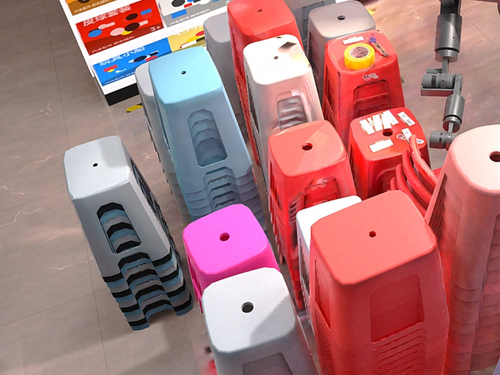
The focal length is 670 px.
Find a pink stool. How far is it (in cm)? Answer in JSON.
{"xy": [470, 156], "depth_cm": 189.3}
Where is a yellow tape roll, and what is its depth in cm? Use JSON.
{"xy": [355, 65], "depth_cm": 285.2}
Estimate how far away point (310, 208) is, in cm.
260.0
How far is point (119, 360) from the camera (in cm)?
314.0
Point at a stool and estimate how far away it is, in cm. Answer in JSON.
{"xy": [382, 90], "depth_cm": 297.3}
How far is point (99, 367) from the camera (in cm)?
312.9
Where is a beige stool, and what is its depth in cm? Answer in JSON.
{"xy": [289, 52], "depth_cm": 285.3}
